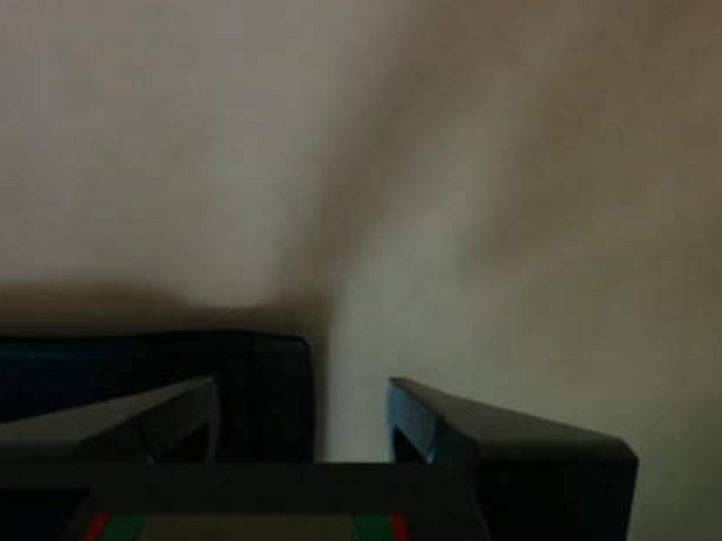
**What's the camera's distance to the spot at (634, 460) in cm? Roughly is fine. Leave out the unit.**
7

**What's the range from the camera to the spot at (185, 362) in cm? Roughly is fine. Leave out the unit.**
16

**Find the depth of the spot at (413, 486). [cm] Roughly is fine. Leave out the unit.**
7

**what is distance of the spot at (463, 381) to the camera
[cm] Roughly is fine. Leave out the unit.**
18

